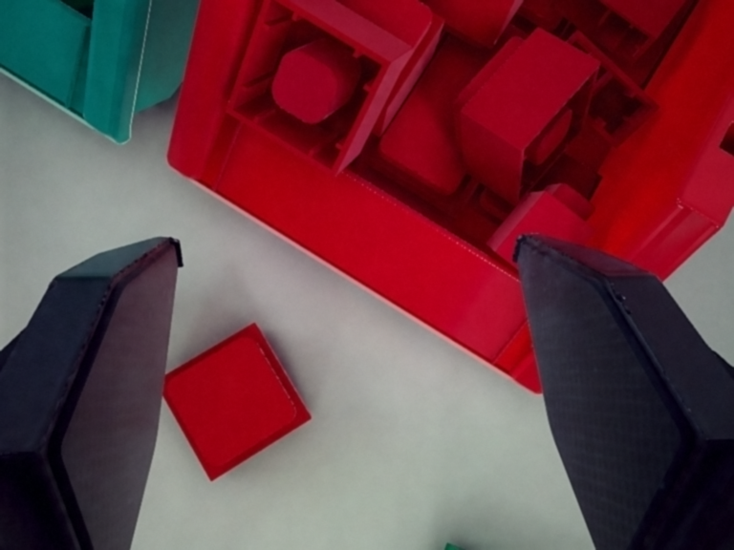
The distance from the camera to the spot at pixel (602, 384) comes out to 8 centimeters.
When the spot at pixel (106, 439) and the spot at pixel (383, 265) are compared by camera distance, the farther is the spot at pixel (383, 265).
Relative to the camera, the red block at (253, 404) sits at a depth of 17 centimeters.
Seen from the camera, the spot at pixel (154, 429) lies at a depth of 9 centimeters.
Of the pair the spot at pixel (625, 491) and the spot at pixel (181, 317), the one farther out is the spot at pixel (181, 317).
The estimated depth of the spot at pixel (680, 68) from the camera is 19 centimeters.
